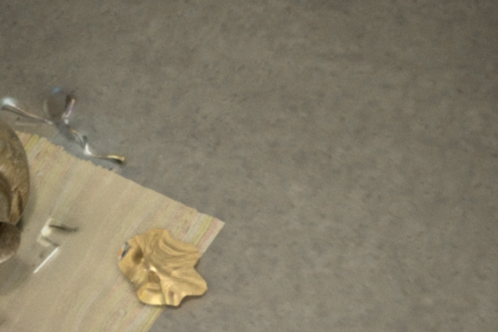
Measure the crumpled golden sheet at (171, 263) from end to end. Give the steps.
Physical size ≈ 16.3 cm
Edges: (130, 282), (198, 251)
Size in pixels = √((198 - 130)² + (282 - 251)²) = 75 px
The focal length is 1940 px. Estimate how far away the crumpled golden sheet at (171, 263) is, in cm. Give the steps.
Depth = focal length · physical size / size in pixels = 1940 · 16.3 / 75 = 421.6 cm
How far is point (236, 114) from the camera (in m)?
4.219
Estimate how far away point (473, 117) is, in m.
4.186
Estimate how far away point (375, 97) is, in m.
4.226
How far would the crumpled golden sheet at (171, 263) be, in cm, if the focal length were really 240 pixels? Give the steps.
Depth = focal length · physical size / size in pixels = 240 · 16.3 / 75 = 52.2 cm
